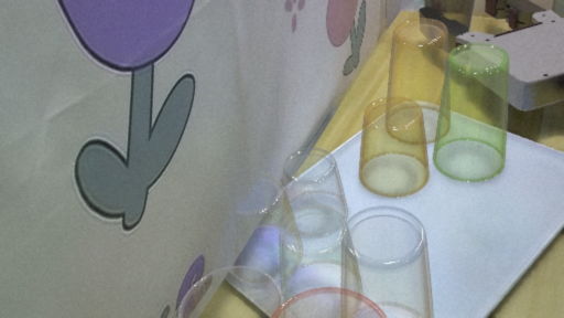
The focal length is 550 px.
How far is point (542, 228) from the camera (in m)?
0.555
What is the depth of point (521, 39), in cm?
70.4
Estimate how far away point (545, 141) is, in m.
0.665
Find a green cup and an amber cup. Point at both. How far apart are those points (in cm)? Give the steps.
Green cup: pixel (457, 155), depth ≈ 60.6 cm
Amber cup: pixel (387, 125), depth ≈ 57.4 cm
Offset across the image ≈ 9.0 cm
Depth offset = 60.6 − 57.4 = 3.2 cm
Distance = √(offset across the image² + depth offset²) = √(9.0² + 3.2²) = 9.6 cm
